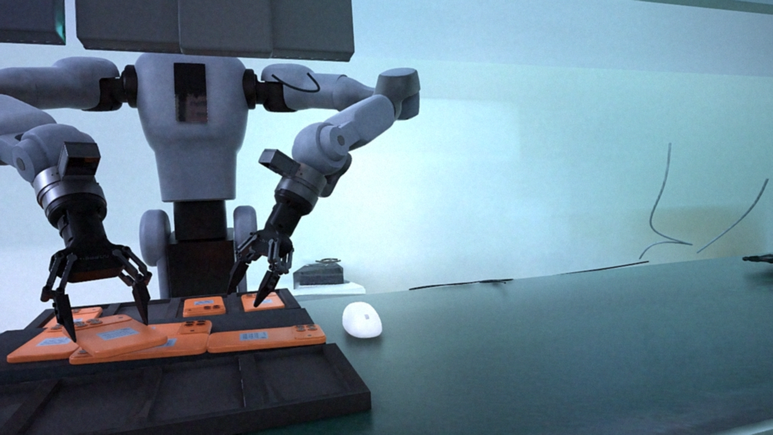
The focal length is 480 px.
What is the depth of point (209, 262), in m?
1.193
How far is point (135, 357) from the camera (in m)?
0.623
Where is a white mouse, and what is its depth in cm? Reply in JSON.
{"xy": [359, 325], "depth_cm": 77.9}
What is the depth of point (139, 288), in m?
0.638
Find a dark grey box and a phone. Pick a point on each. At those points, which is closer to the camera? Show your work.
Dark grey box: pixel (335, 273), depth ≈ 205.4 cm
Phone: pixel (259, 342), depth ≈ 66.8 cm
Comparison: 66.8 < 205.4
Closer to the camera: phone
